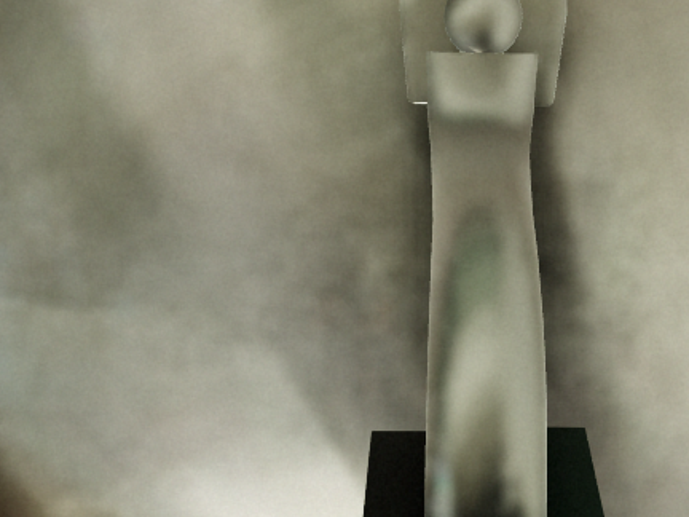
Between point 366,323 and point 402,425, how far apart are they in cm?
1.6

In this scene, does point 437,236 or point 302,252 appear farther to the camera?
point 302,252

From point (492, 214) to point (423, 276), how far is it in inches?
1.12

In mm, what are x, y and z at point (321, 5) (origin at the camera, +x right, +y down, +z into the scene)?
(-3, -29, 110)

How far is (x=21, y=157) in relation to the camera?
126mm

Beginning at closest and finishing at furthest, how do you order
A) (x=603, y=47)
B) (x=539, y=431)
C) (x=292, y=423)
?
(x=539, y=431)
(x=603, y=47)
(x=292, y=423)

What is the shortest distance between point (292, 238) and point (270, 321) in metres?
0.012

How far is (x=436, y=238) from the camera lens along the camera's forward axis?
9.1cm

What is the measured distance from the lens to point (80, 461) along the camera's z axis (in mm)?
143

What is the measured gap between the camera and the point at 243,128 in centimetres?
11.5

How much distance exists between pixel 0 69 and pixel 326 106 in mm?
43

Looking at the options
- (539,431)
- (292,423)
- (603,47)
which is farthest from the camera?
(292,423)

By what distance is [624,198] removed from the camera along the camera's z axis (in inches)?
4.37

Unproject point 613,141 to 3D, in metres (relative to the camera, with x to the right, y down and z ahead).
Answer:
(0.032, -0.014, 0.109)

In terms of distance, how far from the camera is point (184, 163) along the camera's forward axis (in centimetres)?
11.9

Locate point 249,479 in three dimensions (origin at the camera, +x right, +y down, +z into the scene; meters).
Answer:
(-0.013, 0.032, 0.135)

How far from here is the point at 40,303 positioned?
0.435 ft

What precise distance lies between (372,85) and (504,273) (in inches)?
1.42

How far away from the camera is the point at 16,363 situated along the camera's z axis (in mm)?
139

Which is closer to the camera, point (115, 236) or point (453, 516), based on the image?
point (453, 516)

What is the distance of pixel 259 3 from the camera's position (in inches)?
4.38

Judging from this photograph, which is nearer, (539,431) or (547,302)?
(539,431)
